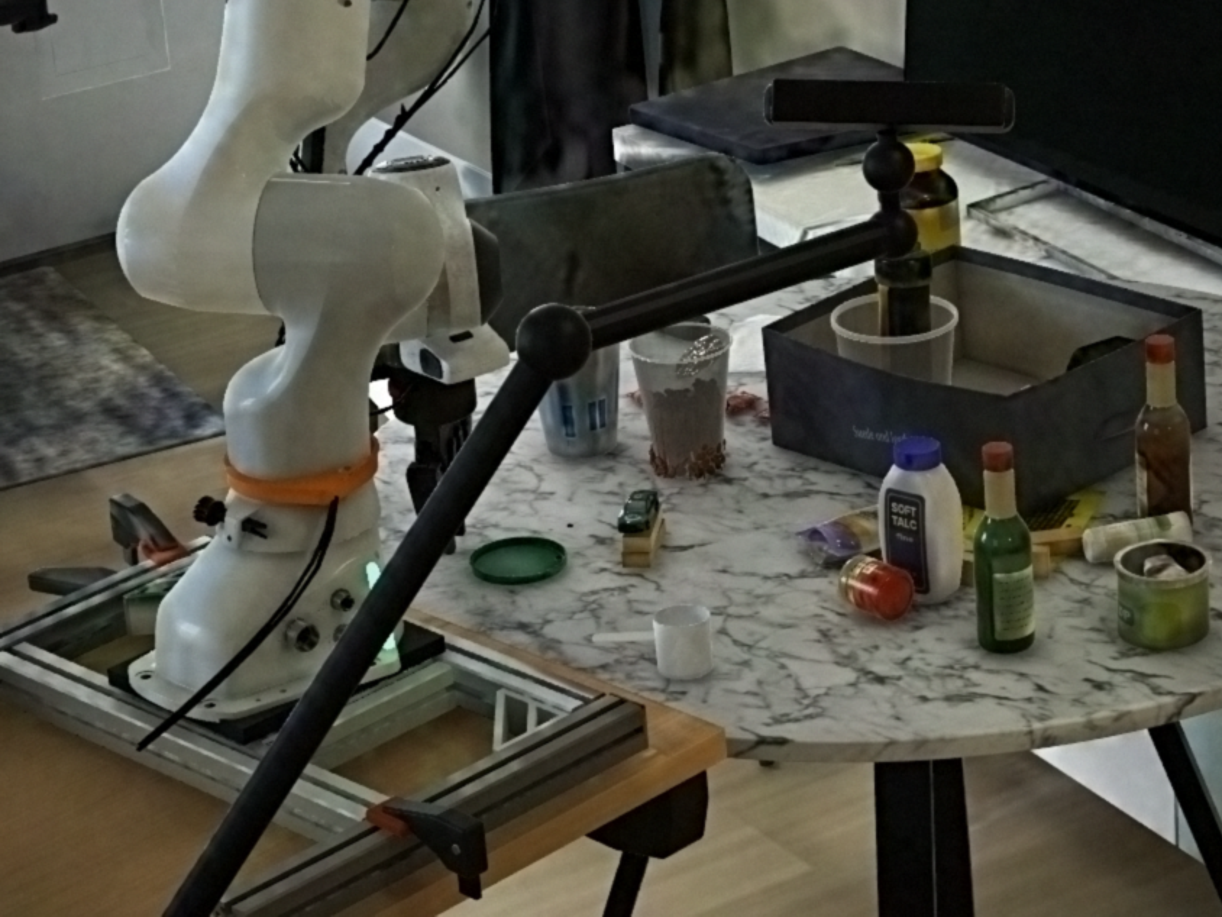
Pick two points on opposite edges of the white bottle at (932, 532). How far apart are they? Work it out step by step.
Physical size ≈ 7.3 cm
Edges: (879, 534), (962, 531)
Size in the image = √((962 - 879)² + (534 - 531)²) = 83 px
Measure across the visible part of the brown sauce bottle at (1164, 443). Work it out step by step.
Physical size ≈ 4.9 cm
Edges: (1135, 445), (1191, 443)
Size in the image = √((1191 - 1135)² + (445 - 443)²) = 56 px
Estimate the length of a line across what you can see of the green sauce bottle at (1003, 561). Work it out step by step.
Physical size ≈ 4.7 cm
Edges: (974, 563), (1032, 560)
Size in the image = √((1032 - 974)² + (563 - 560)²) = 58 px
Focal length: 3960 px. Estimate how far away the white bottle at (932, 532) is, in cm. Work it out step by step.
Depth = focal length × physical size / size in the image = 3960 × 7.3 / 83 = 348.3 cm
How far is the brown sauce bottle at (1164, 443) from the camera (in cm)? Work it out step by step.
Depth = focal length × physical size / size in the image = 3960 × 4.9 / 56 = 346.5 cm
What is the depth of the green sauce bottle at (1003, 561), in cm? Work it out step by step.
Depth = focal length × physical size / size in the image = 3960 × 4.7 / 58 = 320.9 cm
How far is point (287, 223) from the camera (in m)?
2.96
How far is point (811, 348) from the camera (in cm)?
359.9
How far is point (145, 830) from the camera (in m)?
2.96
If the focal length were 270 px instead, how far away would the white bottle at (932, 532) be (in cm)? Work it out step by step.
Depth = focal length × physical size / size in the image = 270 × 7.3 / 83 = 23.7 cm
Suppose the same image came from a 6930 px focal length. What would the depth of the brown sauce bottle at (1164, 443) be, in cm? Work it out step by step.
Depth = focal length × physical size / size in the image = 6930 × 4.9 / 56 = 606.4 cm
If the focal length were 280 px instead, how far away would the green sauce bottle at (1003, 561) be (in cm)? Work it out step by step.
Depth = focal length × physical size / size in the image = 280 × 4.7 / 58 = 22.7 cm
